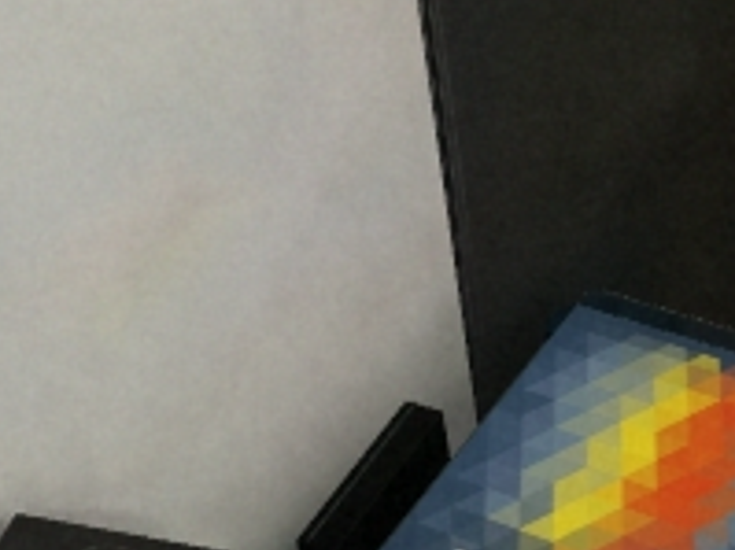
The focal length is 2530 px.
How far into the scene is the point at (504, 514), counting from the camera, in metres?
Approximately 1.24 m

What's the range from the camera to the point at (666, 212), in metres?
Approximately 1.54 m

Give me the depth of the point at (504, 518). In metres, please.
Approximately 1.24 m

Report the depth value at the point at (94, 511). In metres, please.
Approximately 1.18 m

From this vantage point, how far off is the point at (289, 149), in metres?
Approximately 1.21 m

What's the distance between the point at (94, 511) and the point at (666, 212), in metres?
Approximately 0.50 m

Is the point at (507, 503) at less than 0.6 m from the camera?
No

